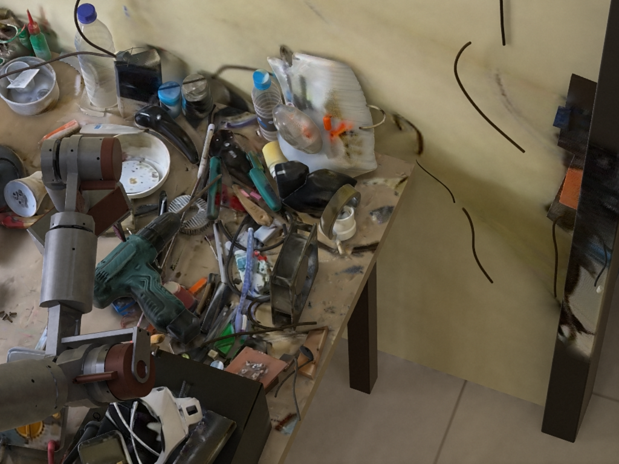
- What distance is the spot at (x=399, y=397) from the camera at (cm)? Roughly is fine. Say it as you would aloud.
- three hundred thirty-six centimetres
- Which is closer to the camera if you compare the spot at (x=401, y=88) and the spot at (x=0, y=375)?
- the spot at (x=0, y=375)
- How far from the camera would you say the cordless drill @ (x=120, y=270) is (cm)? Roughly is fine. Say it as you would aloud.
- two hundred sixty-five centimetres
- So how far away from us is the spot at (x=152, y=374) in this picture (cm)? Roughly is fine. Say it as you would aloud.
- two hundred twenty-one centimetres
